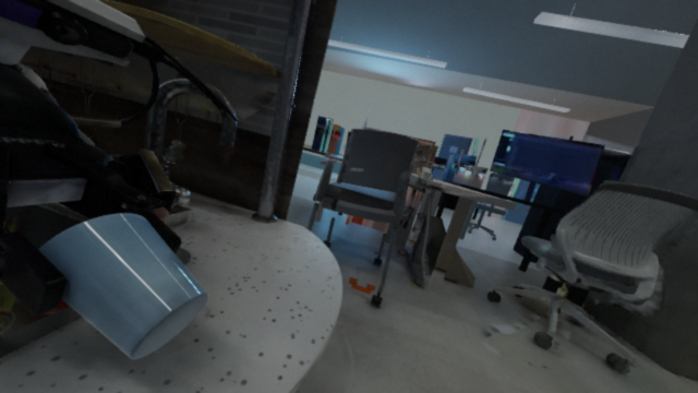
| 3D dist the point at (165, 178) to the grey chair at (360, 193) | 945 millimetres |
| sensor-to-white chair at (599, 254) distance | 1130 millimetres |
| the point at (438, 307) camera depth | 1268 millimetres |
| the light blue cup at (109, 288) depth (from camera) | 102 millimetres |
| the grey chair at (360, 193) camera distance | 1099 millimetres |
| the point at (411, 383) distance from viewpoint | 770 millimetres |
